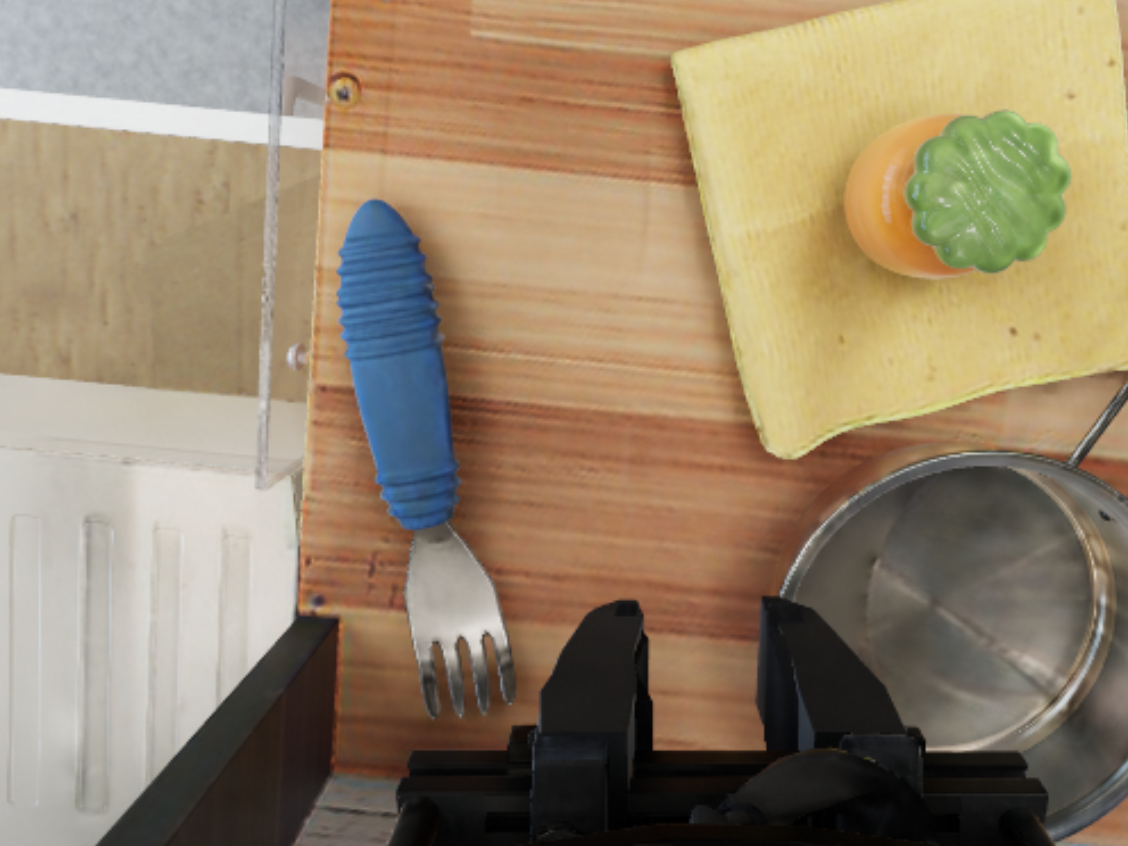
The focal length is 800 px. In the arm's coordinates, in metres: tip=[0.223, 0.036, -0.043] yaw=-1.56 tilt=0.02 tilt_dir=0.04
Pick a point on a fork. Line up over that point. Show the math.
Fork: pixel (417, 440)
Where the gripper would land: (687, 562)
Gap right in the picture ≈ -0.068 m
Gap up in the picture ≈ 0.038 m
Picture right, in the arm's axes = (cos(yaw), sin(yaw)) = (cos(-1.56), sin(-1.56)) = (0.011, -1.000)
Picture up, in the arm's axes = (-sin(yaw), cos(yaw)) = (1.000, 0.011)
Move = gap right × picture right + gap up × picture up = -0.068 × (0.011, -1.000) + 0.038 × (1.000, 0.011) = (0.037, 0.068) m
Goal = tip + move = (0.223, 0.036) + (0.037, 0.068) = (0.260, 0.104) m
Distance to move = √(0.037² + 0.068²) = 0.077 m
Already lined up (within 0.02 m)? 0.077 ≥ 0.02, so no
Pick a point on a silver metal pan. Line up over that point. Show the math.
Silver metal pan: pixel (1088, 631)
Where the gripper would land: (687, 562)
Gap right in the picture ≈ 0.109 m
Gap up in the picture ≈ -0.019 m
Picture right, in the arm's axes = (cos(yaw), sin(yaw)) = (cos(-1.56), sin(-1.56)) = (0.011, -1.000)
Picture up, in the arm's axes = (-sin(yaw), cos(yaw)) = (1.000, 0.011)
Move = gap right × picture right + gap up × picture up = 0.109 × (0.011, -1.000) + (-0.019) × (1.000, 0.011) = (-0.018, -0.109) m
Goal = tip + move = (0.223, 0.036) + (-0.018, -0.109) = (0.205, -0.073) m
Distance to move = √((-0.018)² + (-0.109)²) = 0.110 m
Already lined up (within 0.02 m)? 0.110 ≥ 0.02, so no
